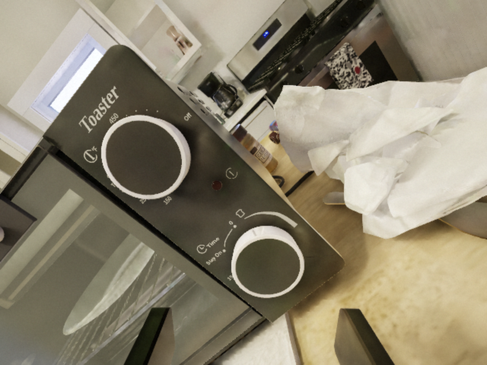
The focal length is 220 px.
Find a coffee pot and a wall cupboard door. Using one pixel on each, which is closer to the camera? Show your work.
Coffee pot: pixel (224, 99), depth ≈ 160.9 cm
Wall cupboard door: pixel (131, 44), depth ≈ 119.6 cm
Compare the depths: 119.6 < 160.9
Answer: wall cupboard door
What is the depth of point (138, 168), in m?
0.11
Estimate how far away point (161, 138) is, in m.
0.11
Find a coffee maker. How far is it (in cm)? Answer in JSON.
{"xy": [211, 84], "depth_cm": 156.6}
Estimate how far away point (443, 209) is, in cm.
10.8
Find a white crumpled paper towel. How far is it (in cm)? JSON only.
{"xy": [423, 143], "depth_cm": 13.3}
